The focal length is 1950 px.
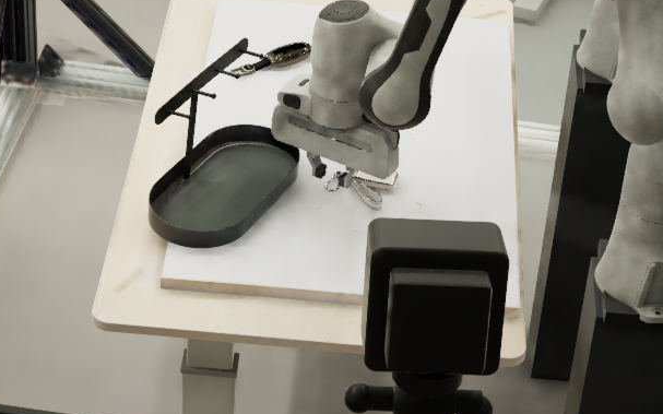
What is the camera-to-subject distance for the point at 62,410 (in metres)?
3.429

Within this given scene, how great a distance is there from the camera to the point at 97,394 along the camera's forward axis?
346.7 cm

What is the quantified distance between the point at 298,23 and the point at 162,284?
741mm

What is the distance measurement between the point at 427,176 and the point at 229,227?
13.97 inches

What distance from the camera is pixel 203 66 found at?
322.4 centimetres

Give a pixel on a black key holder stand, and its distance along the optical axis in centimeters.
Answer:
(229, 191), 289.9 centimeters

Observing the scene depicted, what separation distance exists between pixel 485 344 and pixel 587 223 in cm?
164.1

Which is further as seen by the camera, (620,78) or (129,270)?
(129,270)

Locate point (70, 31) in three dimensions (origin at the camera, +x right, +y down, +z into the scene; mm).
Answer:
(-600, -404, 4468)

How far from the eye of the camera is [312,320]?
2.704 metres

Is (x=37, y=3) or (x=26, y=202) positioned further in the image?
(x=37, y=3)

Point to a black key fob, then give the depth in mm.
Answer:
(279, 56), 3216 mm

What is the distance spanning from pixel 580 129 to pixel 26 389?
108.3cm

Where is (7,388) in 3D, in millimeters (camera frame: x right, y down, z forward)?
(-578, 323, 3466)

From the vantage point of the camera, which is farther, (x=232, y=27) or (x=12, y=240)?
(x=12, y=240)

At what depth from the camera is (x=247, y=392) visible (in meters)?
3.496

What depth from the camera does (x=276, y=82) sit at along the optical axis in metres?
3.159

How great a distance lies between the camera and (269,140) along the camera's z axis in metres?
3.006

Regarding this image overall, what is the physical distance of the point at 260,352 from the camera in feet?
11.776
